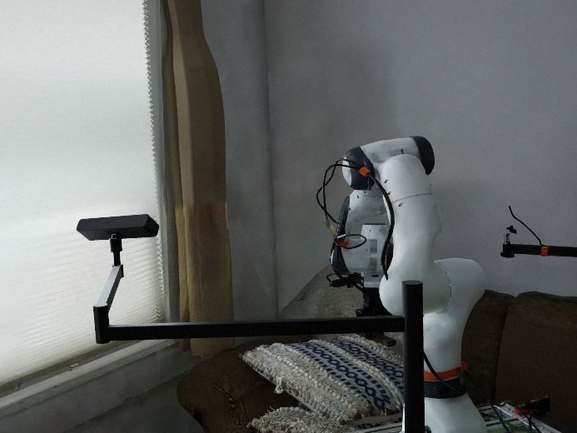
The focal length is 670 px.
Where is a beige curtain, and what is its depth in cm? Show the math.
Location: (204, 246)
Edges: (170, 158), (225, 155)
Apparent size = √((225 − 170)² + (158 − 155)²) = 55 px
True size ≈ 18.3 cm
Distance from the camera = focal length × true size ÷ apparent size = 670 × 18.3 ÷ 55 = 222.9 cm
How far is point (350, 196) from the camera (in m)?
1.803
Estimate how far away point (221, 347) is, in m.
2.240
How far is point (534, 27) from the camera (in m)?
2.363
